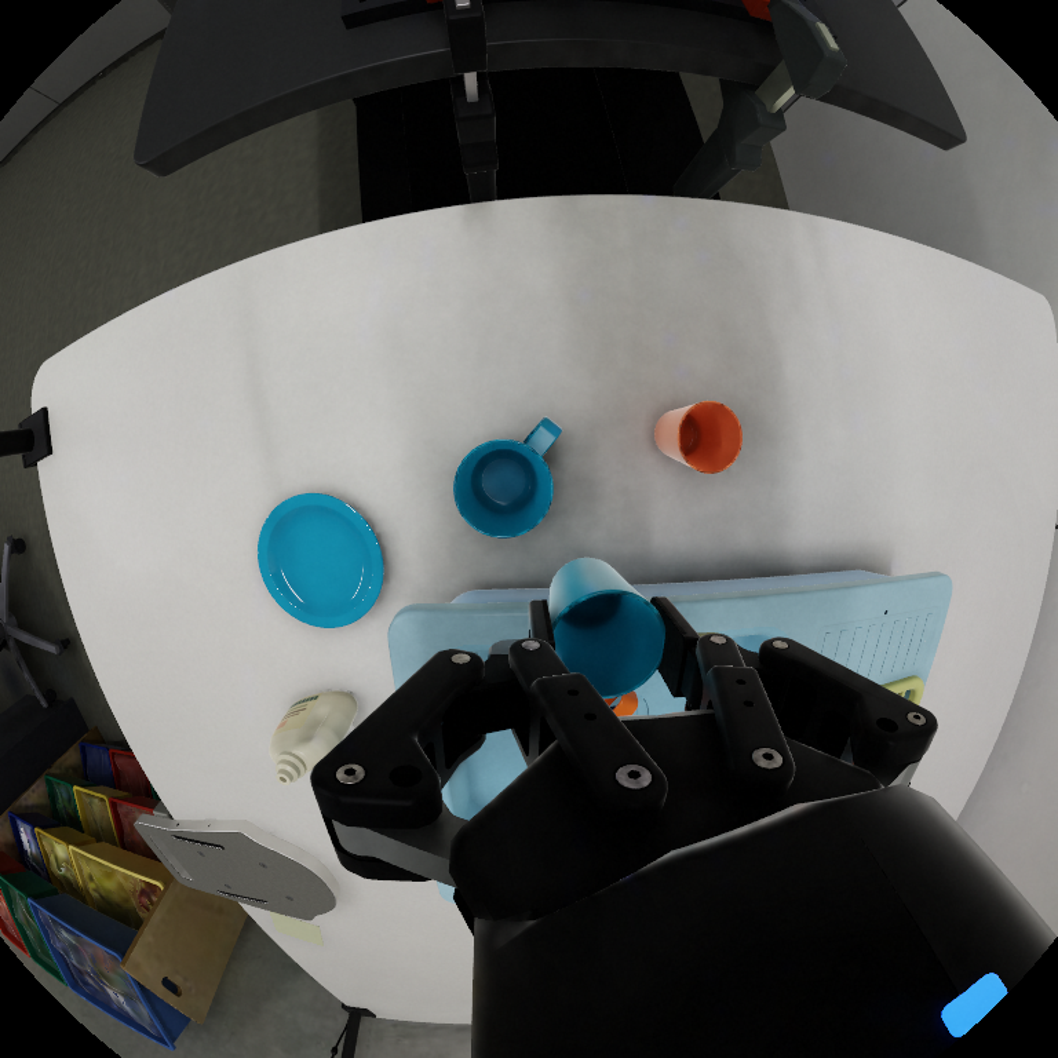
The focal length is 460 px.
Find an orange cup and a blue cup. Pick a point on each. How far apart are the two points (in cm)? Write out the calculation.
Orange cup: at (697, 445), depth ≈ 28.9 cm
Blue cup: at (502, 469), depth ≈ 29.1 cm
Gap across the image ≈ 13.1 cm
Depth gap = 29.1 − 28.9 = 0.2 cm
Straight-line distance = √(gap across the image² + depth gap²) = √(13.1² + 0.2²) = 13.1 cm
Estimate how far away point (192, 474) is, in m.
0.283
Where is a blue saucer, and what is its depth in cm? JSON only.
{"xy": [335, 590], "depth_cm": 30.4}
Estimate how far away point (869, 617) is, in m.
0.240
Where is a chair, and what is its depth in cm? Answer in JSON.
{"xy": [18, 548], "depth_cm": 86.2}
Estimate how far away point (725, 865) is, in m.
0.031
